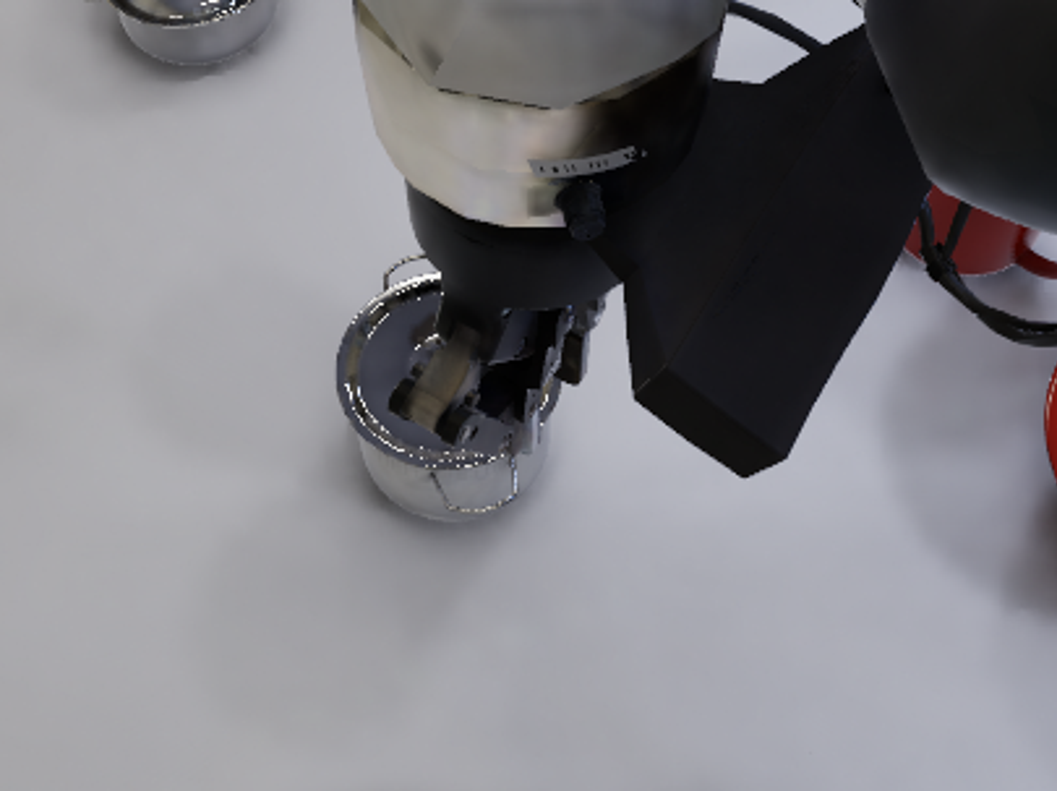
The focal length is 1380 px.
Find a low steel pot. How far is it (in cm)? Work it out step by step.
Location: (210, 50)
Opposite edges: (127, 32), (266, 32)
Span in pixels = 266 - 127 = 139 px
Actual span: about 7.6 cm
Depth = focal length * actual span / span in pixels = 1380 * 7.6 / 139 = 75.5 cm
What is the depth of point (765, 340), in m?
0.324
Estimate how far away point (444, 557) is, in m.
0.632
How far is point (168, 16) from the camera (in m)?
0.742
